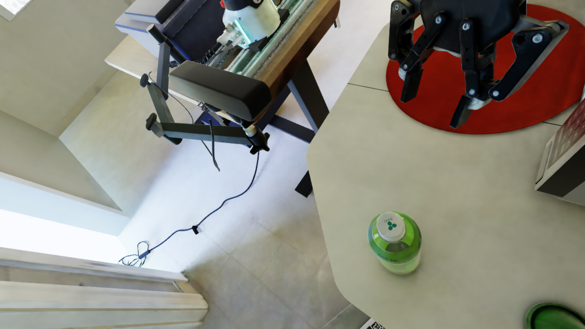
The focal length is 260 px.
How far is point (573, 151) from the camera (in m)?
0.298
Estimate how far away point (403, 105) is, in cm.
58.2
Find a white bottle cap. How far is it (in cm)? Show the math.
Location: (393, 227)
Edges: (386, 212), (395, 240)
Size in the image = √((395 - 386)² + (240 - 212)²) = 29 px
Real size ≈ 3.2 cm
Distance = focal length × real size / size in the image = 260 × 3.2 / 29 = 28.7 cm
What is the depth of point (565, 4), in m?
0.545
